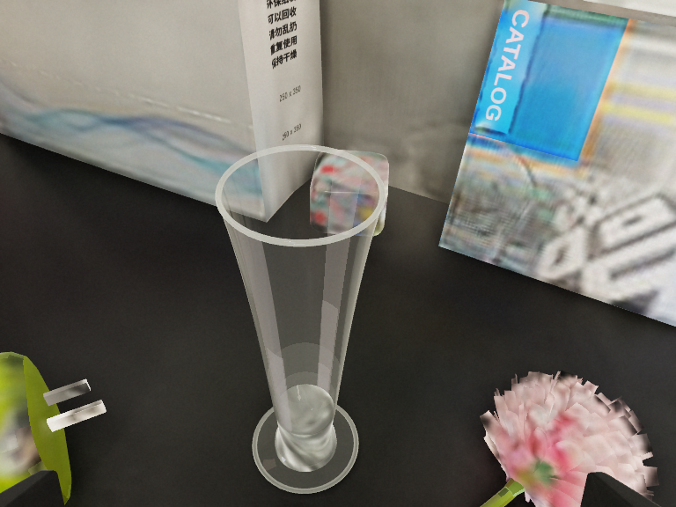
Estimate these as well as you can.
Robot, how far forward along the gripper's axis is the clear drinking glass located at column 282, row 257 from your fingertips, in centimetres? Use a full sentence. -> Projected onto the approach axis, the distance from the fingertips to the clear drinking glass located at column 282, row 257 comes to 5.2 cm.
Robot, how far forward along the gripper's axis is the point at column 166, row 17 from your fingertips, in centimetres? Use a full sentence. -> Projected onto the approach axis, the distance from the fingertips to the point at column 166, row 17 comes to 22.7 cm.
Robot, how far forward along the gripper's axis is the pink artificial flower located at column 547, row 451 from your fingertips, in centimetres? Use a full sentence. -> Projected onto the approach axis, the distance from the fingertips to the pink artificial flower located at column 547, row 451 comes to 8.7 cm.
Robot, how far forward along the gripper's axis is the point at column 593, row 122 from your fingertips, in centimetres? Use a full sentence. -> Projected onto the approach axis, the distance from the fingertips to the point at column 593, row 122 comes to 21.4 cm.
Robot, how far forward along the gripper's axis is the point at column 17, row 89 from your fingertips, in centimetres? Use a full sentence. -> Projected onto the approach axis, the distance from the fingertips to the point at column 17, row 89 comes to 32.0 cm.
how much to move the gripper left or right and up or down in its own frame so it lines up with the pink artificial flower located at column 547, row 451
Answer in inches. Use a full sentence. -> To line the gripper up with the pink artificial flower located at column 547, row 451 in its own frame, it should move 3.3 in right and 2.6 in down.
